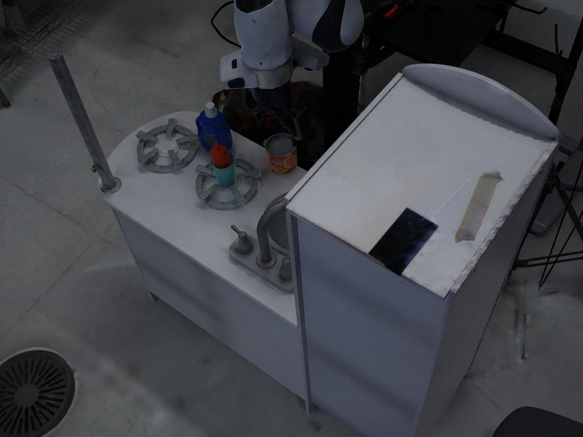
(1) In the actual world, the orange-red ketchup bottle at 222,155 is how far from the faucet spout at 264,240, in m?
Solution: 0.22 metres
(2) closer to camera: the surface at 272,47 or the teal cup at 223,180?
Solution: the surface at 272,47
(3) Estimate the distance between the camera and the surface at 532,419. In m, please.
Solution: 1.10 metres
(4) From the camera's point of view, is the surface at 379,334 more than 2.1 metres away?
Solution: no
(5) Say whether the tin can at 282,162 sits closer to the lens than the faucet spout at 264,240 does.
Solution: no
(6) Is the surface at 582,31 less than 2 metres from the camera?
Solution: yes
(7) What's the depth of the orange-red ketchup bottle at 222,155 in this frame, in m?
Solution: 1.32 metres
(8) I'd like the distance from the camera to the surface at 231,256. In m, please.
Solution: 1.29 metres
